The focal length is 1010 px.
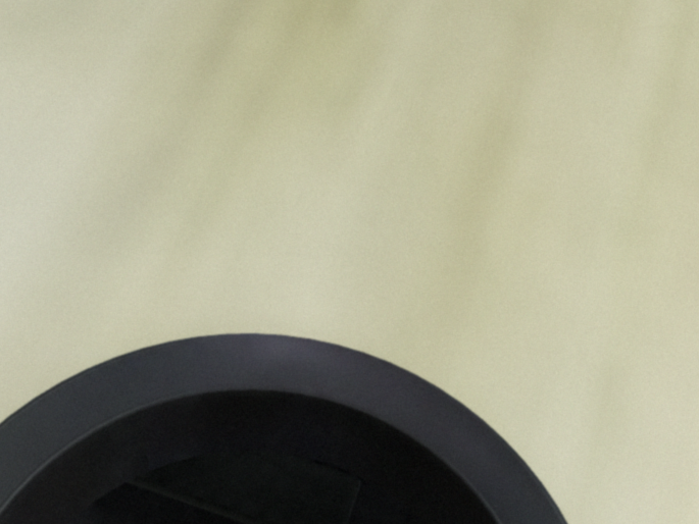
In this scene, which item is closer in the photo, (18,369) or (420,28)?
(18,369)

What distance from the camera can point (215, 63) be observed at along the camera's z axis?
0.178 m

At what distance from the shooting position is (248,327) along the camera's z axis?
15.0cm

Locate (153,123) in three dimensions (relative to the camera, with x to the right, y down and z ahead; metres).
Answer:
(-0.032, -0.023, 0.169)

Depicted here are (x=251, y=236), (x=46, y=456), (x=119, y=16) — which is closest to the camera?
(x=46, y=456)

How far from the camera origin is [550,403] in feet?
0.487

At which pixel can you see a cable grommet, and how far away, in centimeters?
(421, 458), 14.3 centimeters

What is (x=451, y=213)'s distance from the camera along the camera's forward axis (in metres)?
0.166

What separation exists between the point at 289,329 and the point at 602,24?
3.60 inches

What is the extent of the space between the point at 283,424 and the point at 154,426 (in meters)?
0.019

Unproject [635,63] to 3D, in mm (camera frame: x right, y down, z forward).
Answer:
(53, -37, 190)

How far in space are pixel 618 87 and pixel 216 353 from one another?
0.092 meters

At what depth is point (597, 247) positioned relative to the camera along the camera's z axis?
0.165 m

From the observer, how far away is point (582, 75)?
0.187m

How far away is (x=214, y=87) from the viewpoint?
0.175 metres

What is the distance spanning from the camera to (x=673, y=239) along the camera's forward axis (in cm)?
16.8

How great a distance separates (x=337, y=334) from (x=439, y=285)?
0.019 meters

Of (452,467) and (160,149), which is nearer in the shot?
(452,467)
